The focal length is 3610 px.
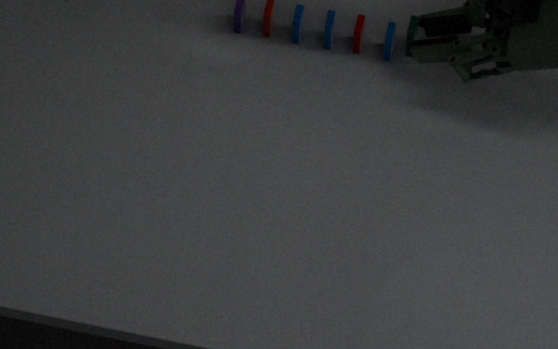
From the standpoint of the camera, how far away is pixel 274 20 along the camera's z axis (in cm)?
360.8

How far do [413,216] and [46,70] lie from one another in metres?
0.395

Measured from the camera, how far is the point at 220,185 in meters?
3.522

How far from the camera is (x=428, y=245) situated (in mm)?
3497

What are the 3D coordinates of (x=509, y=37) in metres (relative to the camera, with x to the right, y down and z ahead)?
(0.222, -0.132, 3.468)

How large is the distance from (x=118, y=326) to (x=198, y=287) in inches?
3.42

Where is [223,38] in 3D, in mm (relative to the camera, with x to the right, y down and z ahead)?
(-56, -135, 3597)

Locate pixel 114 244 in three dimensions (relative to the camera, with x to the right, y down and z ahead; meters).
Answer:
(-0.159, 0.068, 3.490)

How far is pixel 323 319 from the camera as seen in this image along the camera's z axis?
3459mm

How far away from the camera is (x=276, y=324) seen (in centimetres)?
345.5

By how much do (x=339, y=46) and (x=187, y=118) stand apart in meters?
0.171

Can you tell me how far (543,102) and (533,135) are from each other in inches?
1.54

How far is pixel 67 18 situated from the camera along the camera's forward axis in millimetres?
3604

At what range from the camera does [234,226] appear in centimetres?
350.2

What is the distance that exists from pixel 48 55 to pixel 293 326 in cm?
38.1

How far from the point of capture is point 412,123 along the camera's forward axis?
140.08 inches

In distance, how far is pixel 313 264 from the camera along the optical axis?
11.435 ft

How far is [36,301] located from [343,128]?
351 millimetres
